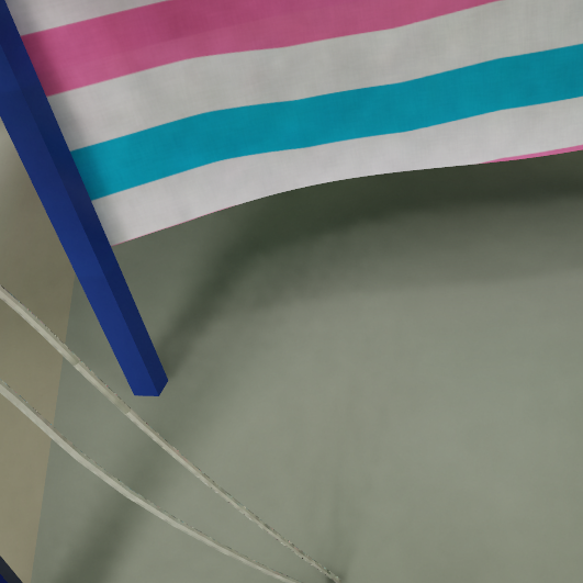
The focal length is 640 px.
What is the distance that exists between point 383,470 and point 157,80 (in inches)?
22.41

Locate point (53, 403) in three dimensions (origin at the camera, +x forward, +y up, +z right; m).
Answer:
(1.049, -0.173, -0.368)

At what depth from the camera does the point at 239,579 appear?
0.738 meters

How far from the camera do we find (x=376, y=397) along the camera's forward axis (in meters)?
0.902

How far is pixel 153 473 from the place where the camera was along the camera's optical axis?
88.8 cm

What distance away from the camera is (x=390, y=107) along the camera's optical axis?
857 millimetres

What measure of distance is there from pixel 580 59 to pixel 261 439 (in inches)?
26.06

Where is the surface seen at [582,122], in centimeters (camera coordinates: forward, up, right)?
(83.1, 23.4, 40.3)

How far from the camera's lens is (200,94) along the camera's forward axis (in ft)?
2.740

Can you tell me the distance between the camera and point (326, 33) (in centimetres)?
80.6

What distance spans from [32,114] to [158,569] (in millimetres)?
541

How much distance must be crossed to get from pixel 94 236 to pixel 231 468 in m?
0.352

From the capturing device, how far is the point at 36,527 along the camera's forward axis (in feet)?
2.833

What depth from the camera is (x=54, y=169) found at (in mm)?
786

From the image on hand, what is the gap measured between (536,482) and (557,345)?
9.44 inches

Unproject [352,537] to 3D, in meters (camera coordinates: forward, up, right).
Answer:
(0.743, -0.281, 0.074)

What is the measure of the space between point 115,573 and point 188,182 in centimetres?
49.6

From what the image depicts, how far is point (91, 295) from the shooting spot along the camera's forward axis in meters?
0.906
